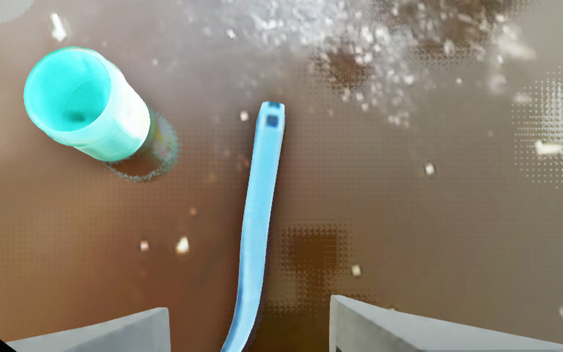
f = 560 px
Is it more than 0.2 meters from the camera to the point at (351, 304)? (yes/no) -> No
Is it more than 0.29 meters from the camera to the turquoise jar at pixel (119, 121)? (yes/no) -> No
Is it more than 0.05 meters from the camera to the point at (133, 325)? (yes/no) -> Yes
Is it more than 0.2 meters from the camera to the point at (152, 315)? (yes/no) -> No
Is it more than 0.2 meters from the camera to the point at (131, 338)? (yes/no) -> No
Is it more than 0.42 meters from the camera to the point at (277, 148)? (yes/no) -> No
